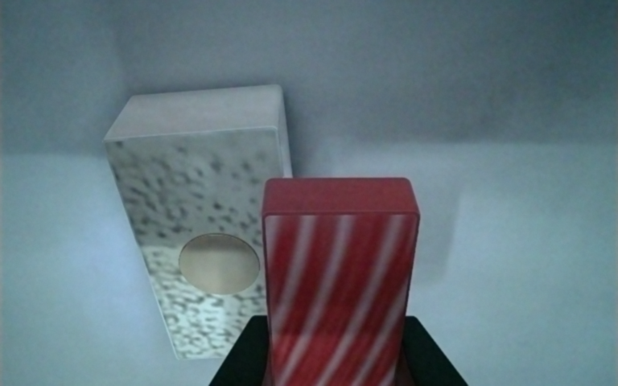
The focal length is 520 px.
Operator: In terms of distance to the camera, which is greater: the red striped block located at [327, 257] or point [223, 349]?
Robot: Point [223, 349].
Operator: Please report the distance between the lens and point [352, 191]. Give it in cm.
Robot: Around 8.5 cm.
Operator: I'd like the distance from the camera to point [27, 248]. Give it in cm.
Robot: Around 15.2 cm.
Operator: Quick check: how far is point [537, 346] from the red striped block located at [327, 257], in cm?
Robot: Around 12.7 cm.
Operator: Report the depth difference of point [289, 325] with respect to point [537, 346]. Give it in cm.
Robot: Around -8.4 cm.
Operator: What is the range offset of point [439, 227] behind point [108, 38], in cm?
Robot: Around 3.1 cm.
